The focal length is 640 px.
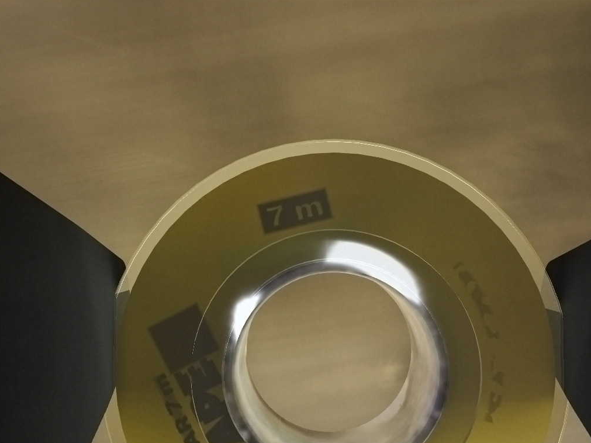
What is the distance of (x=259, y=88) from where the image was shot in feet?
0.56

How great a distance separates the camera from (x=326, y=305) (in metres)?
0.17

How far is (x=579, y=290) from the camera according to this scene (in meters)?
0.07

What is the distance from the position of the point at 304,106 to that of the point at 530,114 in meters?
0.06

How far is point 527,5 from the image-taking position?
17.2cm

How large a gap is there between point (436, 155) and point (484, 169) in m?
0.01

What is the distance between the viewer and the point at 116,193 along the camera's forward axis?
171 mm

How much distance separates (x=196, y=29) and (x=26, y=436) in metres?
0.14

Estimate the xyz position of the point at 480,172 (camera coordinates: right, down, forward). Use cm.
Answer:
(4.9, -1.3, 17.1)

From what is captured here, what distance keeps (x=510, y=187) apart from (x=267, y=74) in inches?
2.81

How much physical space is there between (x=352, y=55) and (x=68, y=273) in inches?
4.90

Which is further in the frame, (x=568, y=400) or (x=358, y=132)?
(x=358, y=132)

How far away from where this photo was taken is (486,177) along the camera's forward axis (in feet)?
0.56

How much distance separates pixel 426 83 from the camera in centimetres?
17.1

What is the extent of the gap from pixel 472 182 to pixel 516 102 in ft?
0.08

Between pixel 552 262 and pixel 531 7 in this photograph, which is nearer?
pixel 552 262

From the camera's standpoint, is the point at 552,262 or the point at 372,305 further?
the point at 372,305

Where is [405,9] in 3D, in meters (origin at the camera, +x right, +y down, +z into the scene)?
(0.030, -0.057, 0.172)

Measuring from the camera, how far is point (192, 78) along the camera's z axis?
171mm

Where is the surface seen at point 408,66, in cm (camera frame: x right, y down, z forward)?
(3.0, -4.1, 17.1)

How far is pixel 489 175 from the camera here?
0.562 ft
